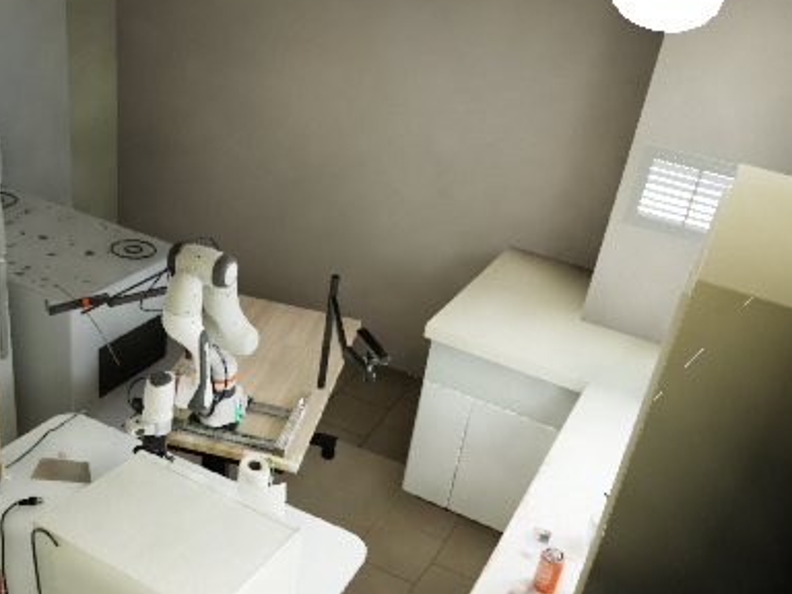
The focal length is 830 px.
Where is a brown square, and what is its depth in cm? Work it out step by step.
Pixel: (64, 469)
Edge pixels: (35, 468), (90, 472)
Span in pixels = sqrt((90 - 35)**2 + (472 - 468)**2) = 55 px
Real span ~ 17.0 cm
Distance = focal length * real span / span in pixels = 830 * 17.0 / 55 = 256.5 cm
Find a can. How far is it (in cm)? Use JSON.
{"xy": [555, 564], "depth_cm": 214.3}
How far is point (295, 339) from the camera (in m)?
3.59
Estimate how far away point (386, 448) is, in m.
4.28
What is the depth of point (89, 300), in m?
2.81
